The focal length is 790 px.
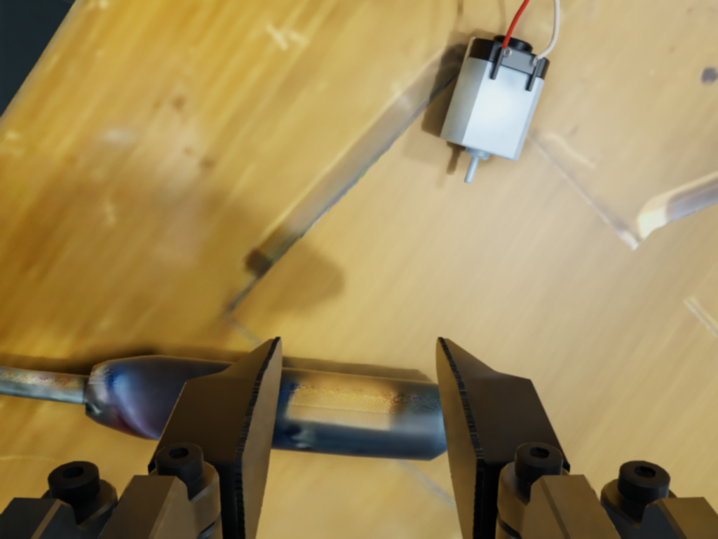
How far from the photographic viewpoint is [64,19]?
7.19 inches

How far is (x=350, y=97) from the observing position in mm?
196

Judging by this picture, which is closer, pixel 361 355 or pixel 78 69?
pixel 78 69

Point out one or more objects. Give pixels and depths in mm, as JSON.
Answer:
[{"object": "small silver motor", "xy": [503, 118], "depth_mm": 187}]

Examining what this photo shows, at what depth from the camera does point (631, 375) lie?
0.225 meters

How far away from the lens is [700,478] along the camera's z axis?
23.7 centimetres

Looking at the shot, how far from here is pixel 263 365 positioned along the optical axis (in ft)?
0.474

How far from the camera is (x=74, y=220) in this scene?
0.636 feet

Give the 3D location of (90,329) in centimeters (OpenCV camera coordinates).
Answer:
(-6.9, 1.5, 20.1)

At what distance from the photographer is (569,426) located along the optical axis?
0.226 meters

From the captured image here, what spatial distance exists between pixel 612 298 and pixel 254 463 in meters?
0.129

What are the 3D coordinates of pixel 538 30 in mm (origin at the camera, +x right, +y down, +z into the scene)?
(45, -60, 198)

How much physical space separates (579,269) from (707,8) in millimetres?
74

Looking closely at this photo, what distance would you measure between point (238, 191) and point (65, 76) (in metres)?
0.048

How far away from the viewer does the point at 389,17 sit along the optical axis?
0.631ft

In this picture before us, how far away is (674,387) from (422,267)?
0.276ft

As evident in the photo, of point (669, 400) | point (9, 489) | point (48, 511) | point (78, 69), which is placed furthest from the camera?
point (669, 400)

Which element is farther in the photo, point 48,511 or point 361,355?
point 361,355
